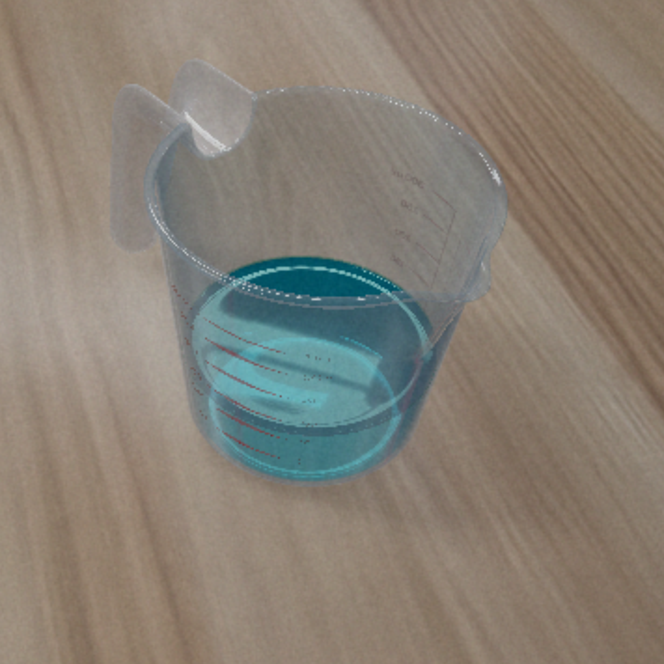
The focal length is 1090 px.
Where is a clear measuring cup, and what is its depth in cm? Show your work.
Position in the image: (388, 222)
Endpoints: (251, 475), (324, 85)
Apparent size = √((324 - 251)² + (475 - 85)²) = 397 px
True size ≈ 11.6 cm
Distance from the camera = focal length × true size / apparent size = 1090 × 11.6 / 397 = 31.8 cm
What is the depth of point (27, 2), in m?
0.538
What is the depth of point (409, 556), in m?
0.308
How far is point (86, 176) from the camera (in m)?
0.436
